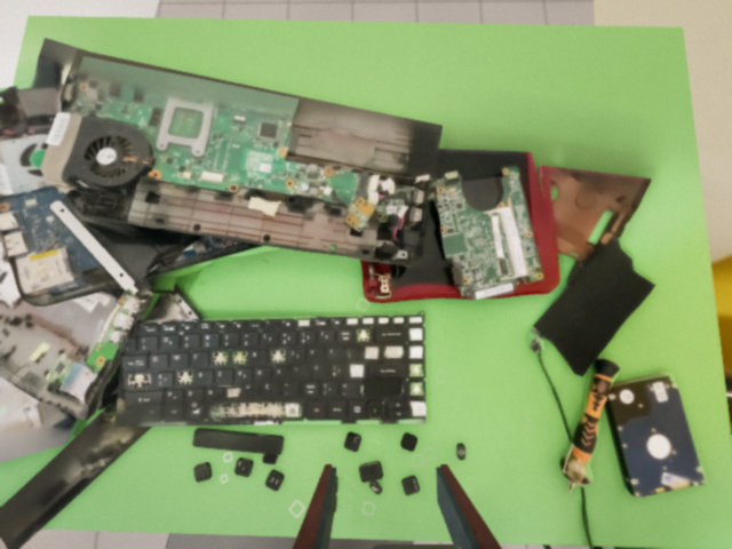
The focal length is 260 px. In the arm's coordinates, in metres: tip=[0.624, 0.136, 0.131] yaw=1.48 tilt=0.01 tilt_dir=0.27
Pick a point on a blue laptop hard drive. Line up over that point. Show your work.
Blue laptop hard drive: at (638, 439)
Spot straight below the gripper: (378, 414)
Gap right in the picture ≈ 0.258 m
Gap up in the picture ≈ -0.024 m
Picture right, in the arm's axes = (cos(yaw), sin(yaw)) = (cos(1.48), sin(1.48)) = (0.091, 0.996)
Picture up, in the arm's axes = (-sin(yaw), cos(yaw)) = (-0.996, 0.091)
Move = gap right × picture right + gap up × picture up = 0.258 × (0.091, 0.996) + (-0.024) × (-0.996, 0.091) = (0.047, 0.255) m
Target = tip + move = (0.624, 0.136) + (0.047, 0.255) = (0.671, 0.391) m
Length of the move = √(0.047² + 0.255²) = 0.259 m
Lined up before the move (within 0.02 m)? 0.259 ≥ 0.02, so no
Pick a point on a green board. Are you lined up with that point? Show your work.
Green board: at (487, 259)
Spot straight below the gripper: (378, 414)
Gap right in the picture ≈ 0.114 m
Gap up in the picture ≈ 0.157 m
Picture right, in the arm's axes = (cos(yaw), sin(yaw)) = (cos(1.48), sin(1.48)) = (0.091, 0.996)
Picture up, in the arm's axes = (-sin(yaw), cos(yaw)) = (-0.996, 0.091)
Move = gap right × picture right + gap up × picture up = 0.114 × (0.091, 0.996) + 0.157 × (-0.996, 0.091) = (-0.146, 0.128) m
Target = tip + move = (0.624, 0.136) + (-0.146, 0.128) = (0.478, 0.264) m
Length of the move = √((-0.146)² + 0.128²) = 0.194 m
Lined up (within 0.02 m)? 0.194 ≥ 0.02, so no
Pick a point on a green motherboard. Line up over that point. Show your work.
Green motherboard: at (275, 141)
Spot straight below the gripper: (378, 414)
Gap right in the picture ≈ -0.099 m
Gap up in the picture ≈ 0.265 m
Picture right, in the arm's axes = (cos(yaw), sin(yaw)) = (cos(1.48), sin(1.48)) = (0.091, 0.996)
Picture up, in the arm's axes = (-sin(yaw), cos(yaw)) = (-0.996, 0.091)
Move = gap right × picture right + gap up × picture up = -0.099 × (0.091, 0.996) + 0.265 × (-0.996, 0.091) = (-0.273, -0.074) m
Target = tip + move = (0.624, 0.136) + (-0.273, -0.074) = (0.351, 0.062) m
Length of the move = √((-0.273)² + (-0.074)²) = 0.283 m
Lined up before the move (within 0.02 m)? 0.283 ≥ 0.02, so no
